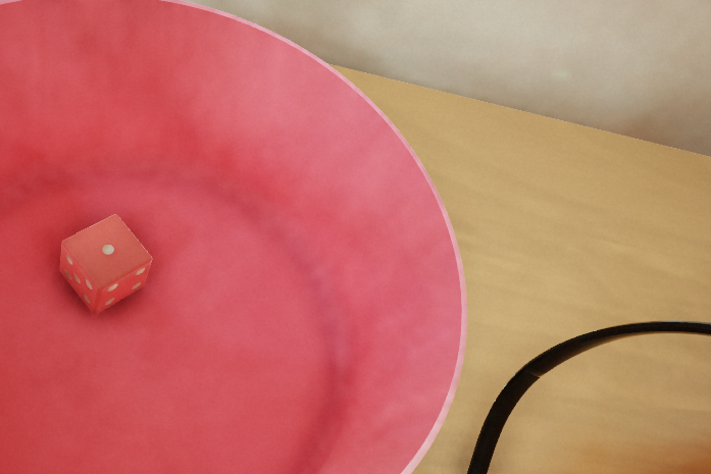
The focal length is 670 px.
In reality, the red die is 1.9 cm wide.
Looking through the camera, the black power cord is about 14.7 cm away.
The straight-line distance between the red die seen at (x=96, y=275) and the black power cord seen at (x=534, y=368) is 9.8 cm.
